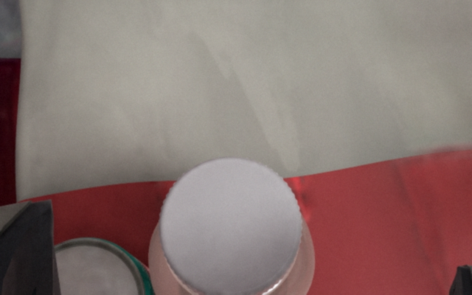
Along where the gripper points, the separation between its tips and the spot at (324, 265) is 194 mm.
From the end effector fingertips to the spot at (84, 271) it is 175 mm.
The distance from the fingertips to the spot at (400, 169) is 282 mm.
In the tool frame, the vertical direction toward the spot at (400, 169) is down.
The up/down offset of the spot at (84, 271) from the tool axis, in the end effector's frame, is 99 mm down.
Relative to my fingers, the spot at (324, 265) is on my right.
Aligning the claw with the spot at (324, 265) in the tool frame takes 51 mm right and 151 mm down.
